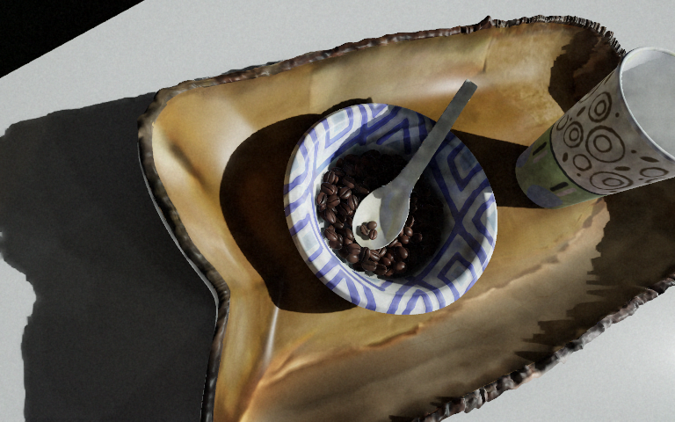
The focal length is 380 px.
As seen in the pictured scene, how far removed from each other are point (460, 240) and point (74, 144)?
11.24 inches

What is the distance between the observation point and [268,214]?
10.53 inches

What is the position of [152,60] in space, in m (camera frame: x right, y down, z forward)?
(-0.149, -0.122, 0.304)

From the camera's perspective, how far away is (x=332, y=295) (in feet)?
0.850

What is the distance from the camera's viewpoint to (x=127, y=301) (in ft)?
0.806

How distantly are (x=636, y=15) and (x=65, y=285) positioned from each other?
67.0 centimetres

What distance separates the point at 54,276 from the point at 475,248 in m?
0.277

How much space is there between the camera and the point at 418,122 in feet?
0.915

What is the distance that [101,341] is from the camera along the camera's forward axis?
23.5 centimetres

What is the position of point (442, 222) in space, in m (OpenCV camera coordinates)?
(0.081, 0.009, 0.292)

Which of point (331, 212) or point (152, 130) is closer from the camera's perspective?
point (152, 130)

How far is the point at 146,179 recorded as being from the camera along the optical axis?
20.2cm

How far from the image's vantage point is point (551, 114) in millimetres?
362

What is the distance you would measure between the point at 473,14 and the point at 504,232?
252mm

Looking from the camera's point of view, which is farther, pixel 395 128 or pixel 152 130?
pixel 395 128

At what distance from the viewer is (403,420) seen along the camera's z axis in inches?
8.11

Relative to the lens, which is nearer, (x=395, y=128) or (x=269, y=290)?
(x=269, y=290)
